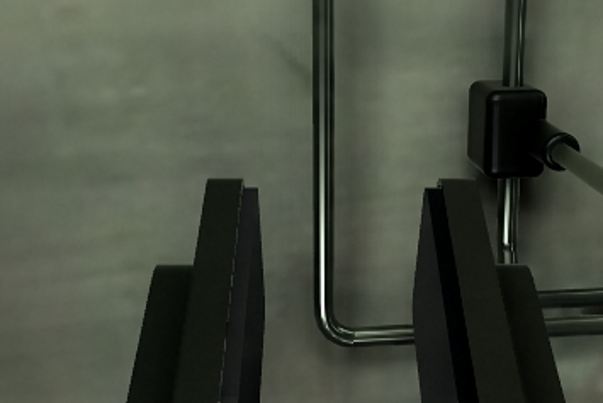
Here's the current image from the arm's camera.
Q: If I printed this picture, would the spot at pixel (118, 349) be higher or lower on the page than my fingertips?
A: lower
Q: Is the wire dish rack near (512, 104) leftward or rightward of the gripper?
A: right
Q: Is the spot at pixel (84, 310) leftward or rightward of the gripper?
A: left
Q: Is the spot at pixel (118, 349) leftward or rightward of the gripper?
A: left
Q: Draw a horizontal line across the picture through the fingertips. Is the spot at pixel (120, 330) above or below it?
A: below
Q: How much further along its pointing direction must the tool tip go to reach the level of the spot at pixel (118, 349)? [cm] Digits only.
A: 1.0
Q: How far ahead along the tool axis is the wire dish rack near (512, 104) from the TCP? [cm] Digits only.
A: 2.4
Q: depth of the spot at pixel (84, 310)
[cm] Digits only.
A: 16.0
